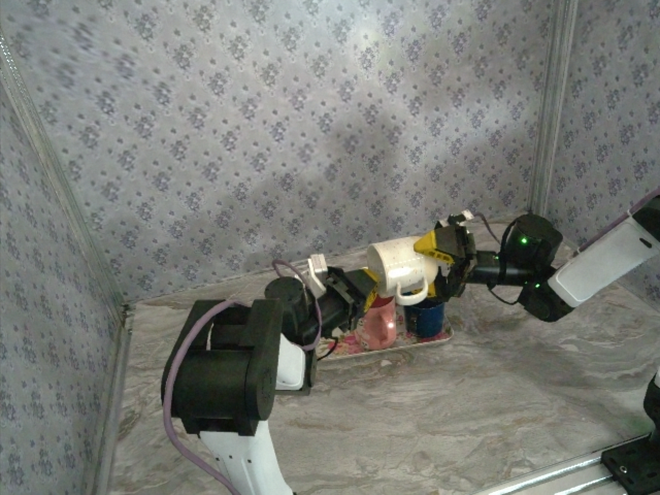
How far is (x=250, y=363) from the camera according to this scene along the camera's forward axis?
42.9 cm

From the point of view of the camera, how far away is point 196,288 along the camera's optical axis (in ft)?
4.183

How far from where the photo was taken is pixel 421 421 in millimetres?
840

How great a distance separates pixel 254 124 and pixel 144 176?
27.7 cm

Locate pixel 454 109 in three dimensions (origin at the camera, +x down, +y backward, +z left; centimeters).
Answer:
(-34.9, -122.4, -31.5)

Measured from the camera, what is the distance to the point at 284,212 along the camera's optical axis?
1242 millimetres

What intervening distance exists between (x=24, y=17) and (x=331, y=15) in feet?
1.948

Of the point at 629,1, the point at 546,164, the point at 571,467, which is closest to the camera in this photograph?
the point at 571,467

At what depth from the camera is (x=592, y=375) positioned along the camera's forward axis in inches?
34.79

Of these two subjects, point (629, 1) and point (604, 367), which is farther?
point (629, 1)

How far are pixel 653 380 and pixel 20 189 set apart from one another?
107.4 cm

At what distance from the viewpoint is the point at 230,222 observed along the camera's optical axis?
121.5 centimetres

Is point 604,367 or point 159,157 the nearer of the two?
point 604,367

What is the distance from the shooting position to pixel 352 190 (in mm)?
1261

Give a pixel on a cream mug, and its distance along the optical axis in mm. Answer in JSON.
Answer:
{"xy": [413, 272], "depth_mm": 751}

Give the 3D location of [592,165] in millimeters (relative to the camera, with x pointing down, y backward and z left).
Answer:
(-203, -1198, -651)

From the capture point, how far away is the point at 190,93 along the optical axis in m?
1.041

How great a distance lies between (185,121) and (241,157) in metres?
0.149
